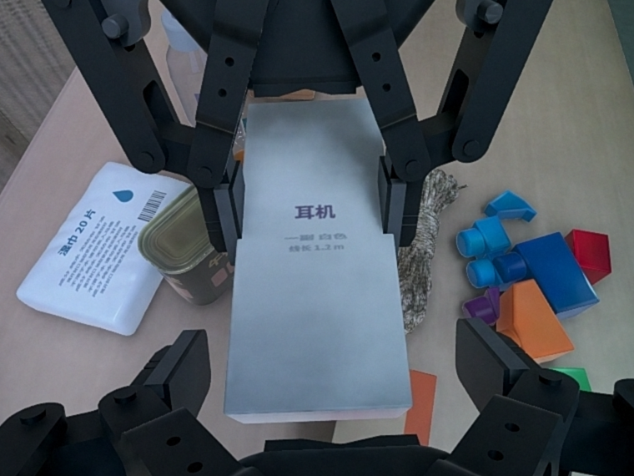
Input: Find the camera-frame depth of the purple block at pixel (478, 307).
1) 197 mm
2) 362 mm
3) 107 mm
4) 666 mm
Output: 2
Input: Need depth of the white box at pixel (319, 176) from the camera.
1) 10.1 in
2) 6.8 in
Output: 2
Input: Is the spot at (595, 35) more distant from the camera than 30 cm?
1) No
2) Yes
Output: 2
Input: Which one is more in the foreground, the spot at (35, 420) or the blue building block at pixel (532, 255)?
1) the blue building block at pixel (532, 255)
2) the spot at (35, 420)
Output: 2
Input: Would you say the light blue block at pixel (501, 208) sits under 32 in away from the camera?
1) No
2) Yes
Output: 2
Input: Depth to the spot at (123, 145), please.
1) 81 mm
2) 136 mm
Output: 2
